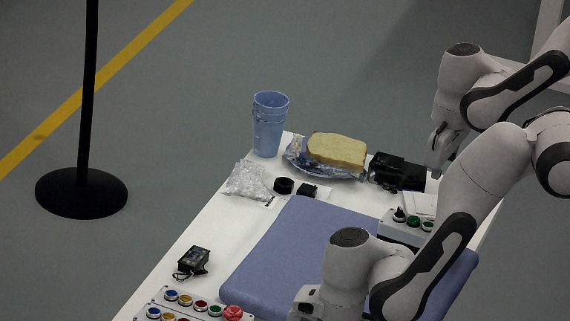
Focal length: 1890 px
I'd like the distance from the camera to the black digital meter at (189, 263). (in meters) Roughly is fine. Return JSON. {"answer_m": 4.0}
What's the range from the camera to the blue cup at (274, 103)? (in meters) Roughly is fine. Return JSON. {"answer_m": 4.5}
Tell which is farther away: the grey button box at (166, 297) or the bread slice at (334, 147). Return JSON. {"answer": "bread slice"}
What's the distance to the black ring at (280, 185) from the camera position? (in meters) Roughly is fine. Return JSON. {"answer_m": 4.3}
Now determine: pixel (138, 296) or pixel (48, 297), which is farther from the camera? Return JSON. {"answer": "pixel (48, 297)"}
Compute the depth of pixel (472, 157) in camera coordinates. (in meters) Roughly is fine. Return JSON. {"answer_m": 3.3}
